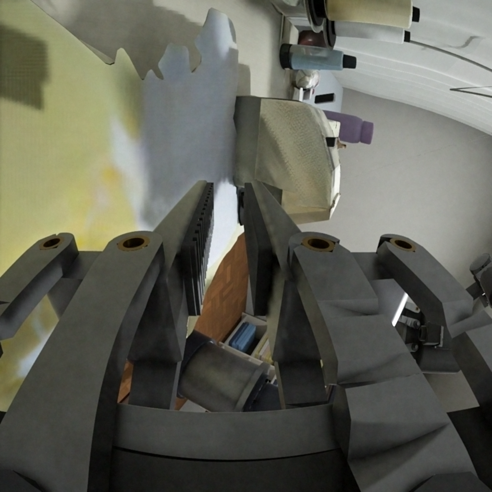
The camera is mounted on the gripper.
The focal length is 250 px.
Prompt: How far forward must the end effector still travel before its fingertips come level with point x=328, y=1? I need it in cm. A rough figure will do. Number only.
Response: 26

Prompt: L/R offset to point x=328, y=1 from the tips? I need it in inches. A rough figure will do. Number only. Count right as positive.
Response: 6

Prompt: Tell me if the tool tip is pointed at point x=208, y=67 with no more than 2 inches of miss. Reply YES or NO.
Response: NO

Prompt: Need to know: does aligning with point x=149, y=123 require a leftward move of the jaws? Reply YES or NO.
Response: YES

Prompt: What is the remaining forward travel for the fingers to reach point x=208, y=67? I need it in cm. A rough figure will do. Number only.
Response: 11

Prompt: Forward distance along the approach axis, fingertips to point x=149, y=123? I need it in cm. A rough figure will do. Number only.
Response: 6

